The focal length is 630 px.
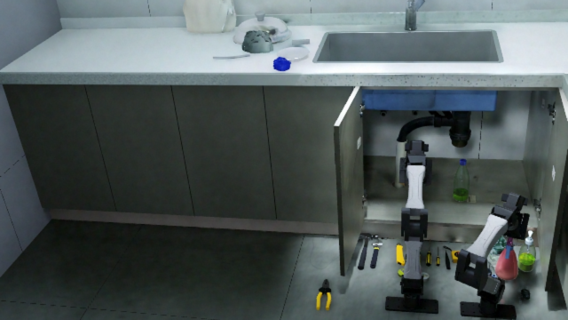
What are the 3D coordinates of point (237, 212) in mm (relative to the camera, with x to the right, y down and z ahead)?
(-211, 235, 2862)

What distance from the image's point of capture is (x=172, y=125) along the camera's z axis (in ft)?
8.858

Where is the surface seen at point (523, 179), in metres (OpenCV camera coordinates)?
(1.113, 0.089, 2.940)

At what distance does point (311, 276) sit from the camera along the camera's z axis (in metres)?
2.637

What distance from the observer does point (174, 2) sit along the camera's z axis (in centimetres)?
304.0

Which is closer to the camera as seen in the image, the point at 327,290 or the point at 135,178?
the point at 327,290

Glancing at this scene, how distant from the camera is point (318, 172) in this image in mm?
2672

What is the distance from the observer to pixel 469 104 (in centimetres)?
249.2

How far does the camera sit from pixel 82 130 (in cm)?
280.7

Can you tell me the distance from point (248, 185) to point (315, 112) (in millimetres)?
481

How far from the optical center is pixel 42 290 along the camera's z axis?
2702 mm

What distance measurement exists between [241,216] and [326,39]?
874mm

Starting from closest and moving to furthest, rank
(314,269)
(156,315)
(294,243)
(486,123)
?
(156,315)
(314,269)
(294,243)
(486,123)

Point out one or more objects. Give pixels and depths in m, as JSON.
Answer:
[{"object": "grey sink basin", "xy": [335, 44], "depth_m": 2.854}, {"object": "pink spray bottle", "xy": [511, 267], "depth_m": 2.483}, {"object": "hammer", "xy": [362, 235], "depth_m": 2.822}]

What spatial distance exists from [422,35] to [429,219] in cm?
79.9

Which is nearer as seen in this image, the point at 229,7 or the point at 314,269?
the point at 314,269

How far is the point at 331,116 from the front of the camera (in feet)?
8.286

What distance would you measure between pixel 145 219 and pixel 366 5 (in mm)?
1450
